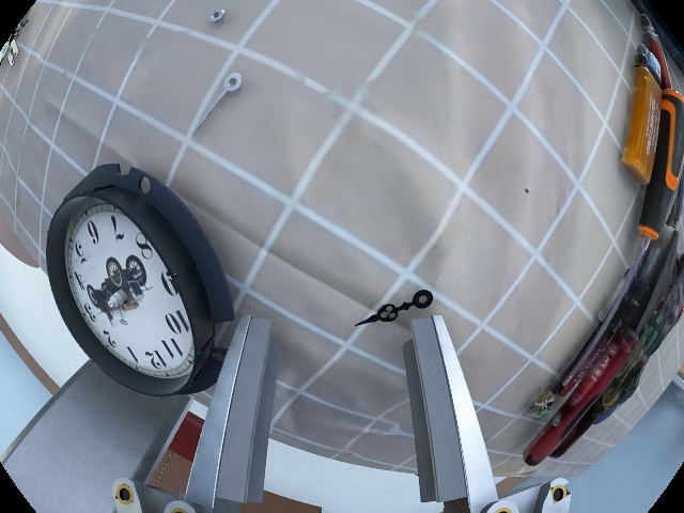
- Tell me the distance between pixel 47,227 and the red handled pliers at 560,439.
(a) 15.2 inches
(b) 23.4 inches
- (a) 15.2 inches
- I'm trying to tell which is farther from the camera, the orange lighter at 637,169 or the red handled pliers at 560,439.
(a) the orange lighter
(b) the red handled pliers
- (b) the red handled pliers
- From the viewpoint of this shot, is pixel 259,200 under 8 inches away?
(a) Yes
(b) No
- (a) Yes
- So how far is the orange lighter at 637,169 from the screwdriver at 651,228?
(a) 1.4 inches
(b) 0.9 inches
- (a) 1.4 inches
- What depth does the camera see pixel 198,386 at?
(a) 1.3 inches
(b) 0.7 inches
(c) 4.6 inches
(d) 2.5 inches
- (c) 4.6 inches
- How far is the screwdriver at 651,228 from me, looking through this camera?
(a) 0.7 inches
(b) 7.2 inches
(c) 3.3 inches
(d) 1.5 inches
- (c) 3.3 inches
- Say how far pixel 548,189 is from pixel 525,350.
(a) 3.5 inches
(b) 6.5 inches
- (a) 3.5 inches
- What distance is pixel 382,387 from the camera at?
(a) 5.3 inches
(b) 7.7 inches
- (a) 5.3 inches
